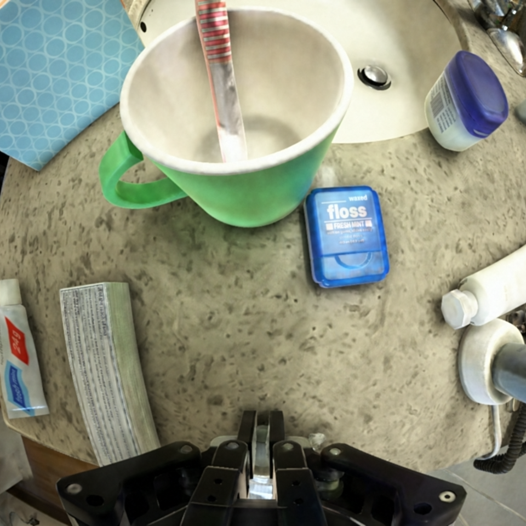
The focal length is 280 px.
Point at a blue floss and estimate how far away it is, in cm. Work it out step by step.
Position in the image: (356, 240)
Opposite edges: (340, 186), (352, 284)
Apparent size = sqrt((352 - 340)^2 + (284 - 186)^2) = 99 px
True size: about 5.1 cm
Distance from the camera = focal length * true size / apparent size = 280 * 5.1 / 99 = 14.4 cm
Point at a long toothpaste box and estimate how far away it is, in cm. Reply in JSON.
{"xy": [106, 423], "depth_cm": 11.6}
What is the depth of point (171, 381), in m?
0.148
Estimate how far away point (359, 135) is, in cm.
29.7
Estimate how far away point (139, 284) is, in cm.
15.3
